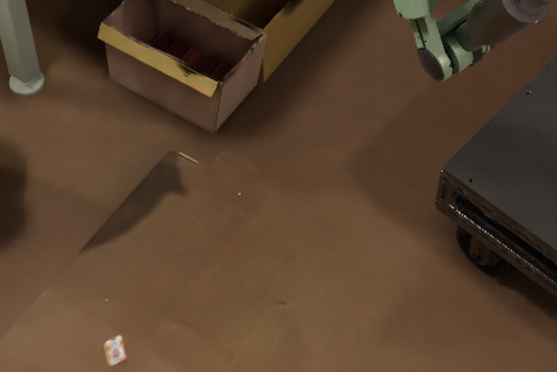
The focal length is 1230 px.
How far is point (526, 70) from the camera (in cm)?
300.3
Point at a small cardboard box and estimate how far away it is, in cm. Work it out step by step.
Position in the image: (136, 59)
Opposite edges: (110, 14), (251, 89)
Size in pixels = √((251 - 110)² + (89 - 14)²) = 160 px
Real size ≈ 36.5 cm
Depth = focal length · real size / size in pixels = 1230 · 36.5 / 160 = 280.6 cm
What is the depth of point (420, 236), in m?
2.66
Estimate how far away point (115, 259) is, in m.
2.57
